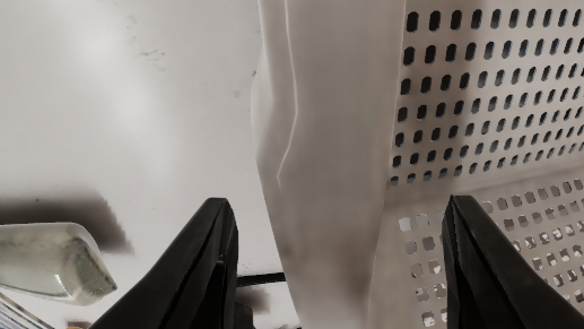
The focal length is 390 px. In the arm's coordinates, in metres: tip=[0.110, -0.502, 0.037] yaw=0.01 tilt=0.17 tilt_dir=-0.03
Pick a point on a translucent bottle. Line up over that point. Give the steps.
Translucent bottle: pixel (20, 260)
Spot straight below the gripper: (307, 58)
Gap right in the image ≈ -0.182 m
Gap up in the image ≈ -0.080 m
Image right, in the arm's axes = (cos(yaw), sin(yaw)) = (cos(0.01), sin(0.01)) = (1.000, 0.010)
Image up, in the arm's axes = (-sin(yaw), cos(yaw)) = (-0.010, 1.000)
Move = gap right · image right + gap up · image up = -0.182 · (1.000, 0.010) + (-0.080) · (-0.010, 1.000) = (-0.181, -0.082) m
Target = tip + move = (0.110, -0.502) + (-0.181, -0.082) = (-0.071, -0.584) m
Length of the move = √((-0.181)² + (-0.082)²) = 0.199 m
Lined up before the move (within 0.02 m)? 0.199 ≥ 0.02, so no
